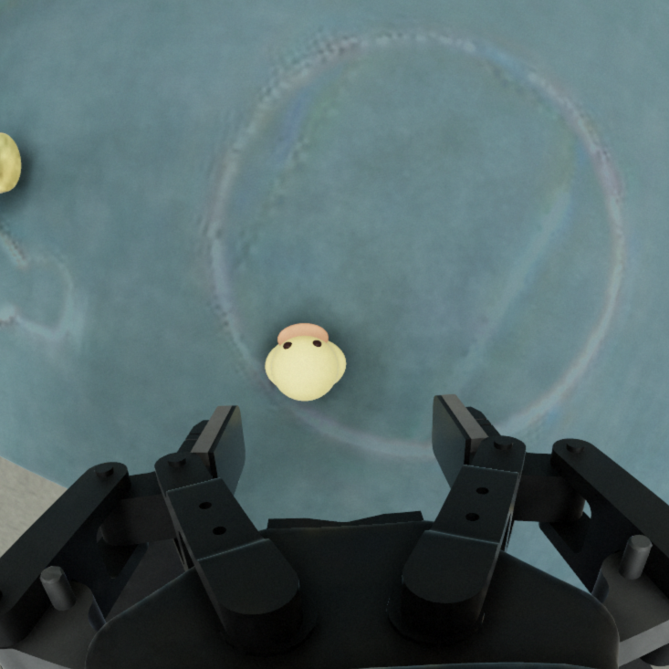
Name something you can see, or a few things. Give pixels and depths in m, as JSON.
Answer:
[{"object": "small yellow toy", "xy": [296, 353], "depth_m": 0.190}]

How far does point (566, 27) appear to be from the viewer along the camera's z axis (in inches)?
7.29

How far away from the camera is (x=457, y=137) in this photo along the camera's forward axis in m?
0.200

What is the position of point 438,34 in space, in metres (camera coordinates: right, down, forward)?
(0.052, -0.149, 0.187)

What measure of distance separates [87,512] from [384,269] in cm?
16.7

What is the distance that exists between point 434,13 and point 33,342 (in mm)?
275

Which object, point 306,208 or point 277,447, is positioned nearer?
point 306,208

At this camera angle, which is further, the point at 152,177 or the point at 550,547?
the point at 550,547

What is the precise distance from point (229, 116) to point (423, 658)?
21.5cm

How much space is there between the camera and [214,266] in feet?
0.691

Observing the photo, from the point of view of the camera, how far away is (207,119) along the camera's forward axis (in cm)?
19.4

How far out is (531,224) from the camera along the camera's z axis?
0.210 m

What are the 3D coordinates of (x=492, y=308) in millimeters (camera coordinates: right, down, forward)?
(79, -13, 219)

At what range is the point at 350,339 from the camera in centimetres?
22.1

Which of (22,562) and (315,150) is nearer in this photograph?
(22,562)

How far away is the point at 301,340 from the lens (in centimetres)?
19.5

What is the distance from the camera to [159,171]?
0.653 ft

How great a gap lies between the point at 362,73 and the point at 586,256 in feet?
0.483
